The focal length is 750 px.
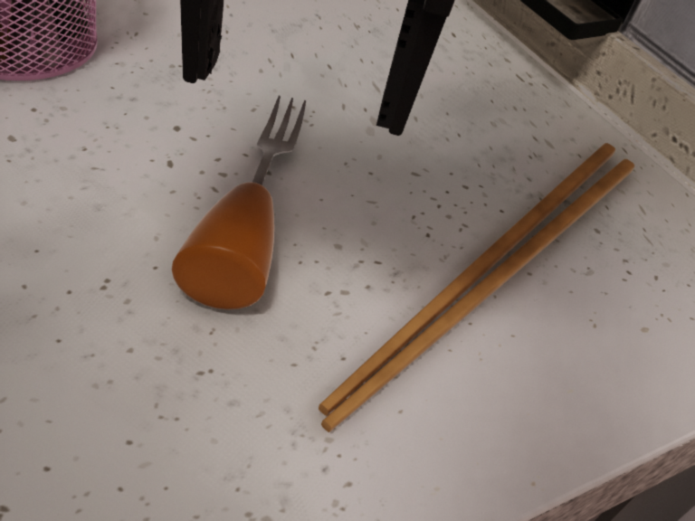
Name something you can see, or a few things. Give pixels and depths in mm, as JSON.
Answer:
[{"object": "pink mesh utensil cup", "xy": [75, 58], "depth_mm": 373}, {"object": "fork", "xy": [209, 269], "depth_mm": 267}, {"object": "wooden chopstick", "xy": [451, 314], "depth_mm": 296}]

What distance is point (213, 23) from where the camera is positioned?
0.19 meters

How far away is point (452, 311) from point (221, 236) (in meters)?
0.10

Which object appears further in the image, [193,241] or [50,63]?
[50,63]

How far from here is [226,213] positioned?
28.2 centimetres

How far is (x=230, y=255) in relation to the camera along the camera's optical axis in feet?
0.86

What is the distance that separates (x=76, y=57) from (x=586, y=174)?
0.26 meters

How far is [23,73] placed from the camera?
13.90 inches

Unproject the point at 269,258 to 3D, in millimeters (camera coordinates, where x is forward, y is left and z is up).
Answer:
(279, 29, 1)

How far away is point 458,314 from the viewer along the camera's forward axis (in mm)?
297

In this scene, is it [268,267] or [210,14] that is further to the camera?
[268,267]

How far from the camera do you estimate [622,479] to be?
276 millimetres

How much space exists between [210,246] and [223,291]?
1.9 cm

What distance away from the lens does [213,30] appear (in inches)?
7.60

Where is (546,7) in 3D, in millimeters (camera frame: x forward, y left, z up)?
(423, -112, 143)

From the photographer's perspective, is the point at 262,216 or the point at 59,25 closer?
the point at 262,216

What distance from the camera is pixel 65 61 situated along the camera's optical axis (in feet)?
1.21

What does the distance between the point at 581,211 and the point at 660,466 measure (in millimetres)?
124
